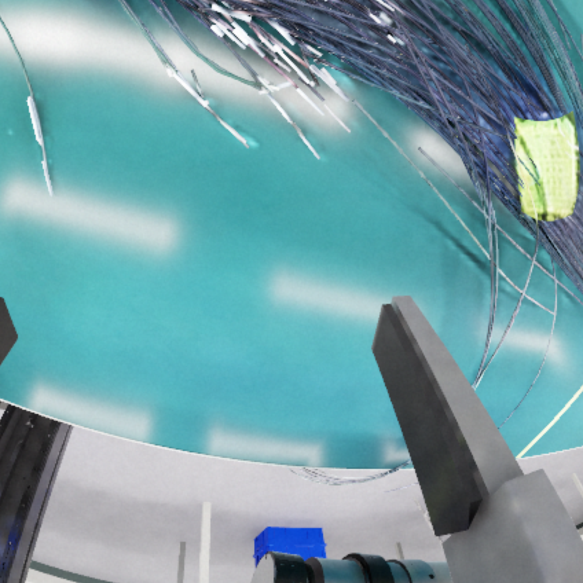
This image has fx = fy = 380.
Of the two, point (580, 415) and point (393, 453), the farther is point (580, 415).
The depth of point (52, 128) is 5 inches.
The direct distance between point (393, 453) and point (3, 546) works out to 25 inches.
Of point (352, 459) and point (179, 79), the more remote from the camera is point (352, 459).
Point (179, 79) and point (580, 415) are 21 inches apart.
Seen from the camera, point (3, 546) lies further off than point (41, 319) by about 9 inches.
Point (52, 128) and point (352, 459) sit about 13 inches from each other.
